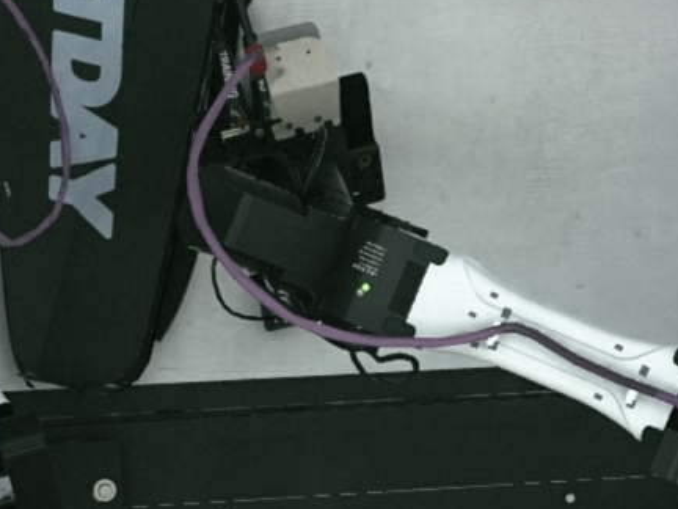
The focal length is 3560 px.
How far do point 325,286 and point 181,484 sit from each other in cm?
32.3

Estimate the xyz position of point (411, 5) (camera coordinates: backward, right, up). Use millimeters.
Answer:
(-2549, 52, 178)

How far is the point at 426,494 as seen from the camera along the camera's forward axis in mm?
2571

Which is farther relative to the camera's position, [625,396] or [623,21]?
[623,21]

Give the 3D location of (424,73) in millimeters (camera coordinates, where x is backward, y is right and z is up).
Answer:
(-2553, 61, 130)

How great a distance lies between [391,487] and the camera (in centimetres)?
257.1

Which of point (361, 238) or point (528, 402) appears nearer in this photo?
point (361, 238)

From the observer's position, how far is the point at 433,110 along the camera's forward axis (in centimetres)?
255.6

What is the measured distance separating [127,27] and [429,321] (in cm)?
39.3

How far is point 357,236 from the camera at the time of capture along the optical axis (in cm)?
224.7

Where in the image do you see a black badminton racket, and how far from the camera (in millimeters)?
[247,40], 2511 millimeters

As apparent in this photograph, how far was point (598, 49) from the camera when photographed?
8.428ft

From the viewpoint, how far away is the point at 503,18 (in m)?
2.56

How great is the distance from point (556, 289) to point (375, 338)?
40.6 centimetres

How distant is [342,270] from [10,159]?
13.38 inches

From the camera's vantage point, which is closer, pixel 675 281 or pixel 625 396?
pixel 625 396

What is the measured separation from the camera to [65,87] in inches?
97.89

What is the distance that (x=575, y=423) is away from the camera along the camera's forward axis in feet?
8.48
